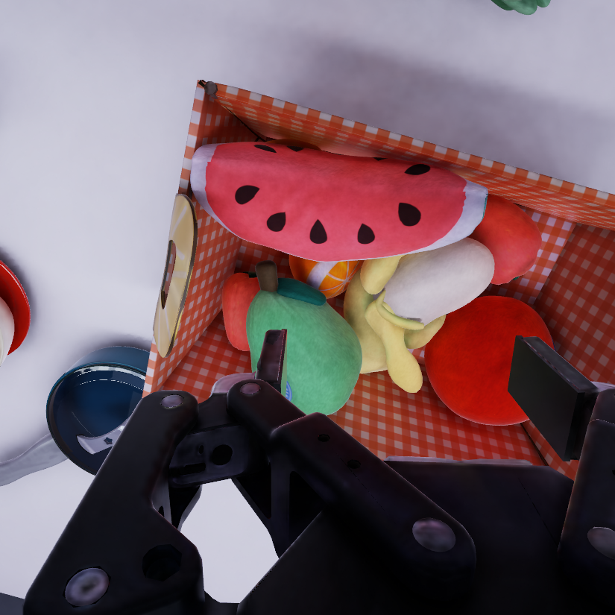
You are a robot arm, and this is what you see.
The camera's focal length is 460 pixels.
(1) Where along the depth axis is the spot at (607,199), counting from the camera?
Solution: around 8.2 inches
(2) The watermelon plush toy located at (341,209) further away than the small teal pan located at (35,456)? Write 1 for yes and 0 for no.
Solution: 0
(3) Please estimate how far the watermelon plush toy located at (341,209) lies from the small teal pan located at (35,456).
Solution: around 13.2 inches
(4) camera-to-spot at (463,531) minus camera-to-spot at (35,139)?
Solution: around -8.8 inches
